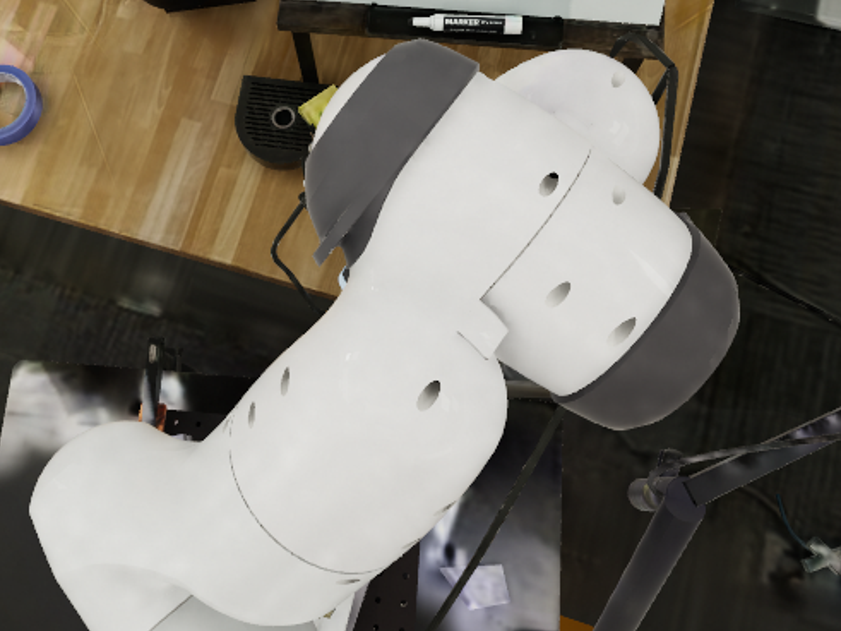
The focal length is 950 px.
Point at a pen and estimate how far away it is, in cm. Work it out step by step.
Pixel: (495, 26)
Endpoints: (407, 21), (505, 24)
Size in pixels = sqrt((505 - 407)^2 + (24 - 21)^2) = 98 px
Physical size: about 9.9 cm
Depth = focal length * physical size / size in pixels = 950 * 9.9 / 98 = 96.0 cm
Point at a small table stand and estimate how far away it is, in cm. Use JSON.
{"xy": [316, 11], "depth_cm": 100.8}
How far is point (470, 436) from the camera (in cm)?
39.3
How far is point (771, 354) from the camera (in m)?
1.758
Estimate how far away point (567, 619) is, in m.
1.662
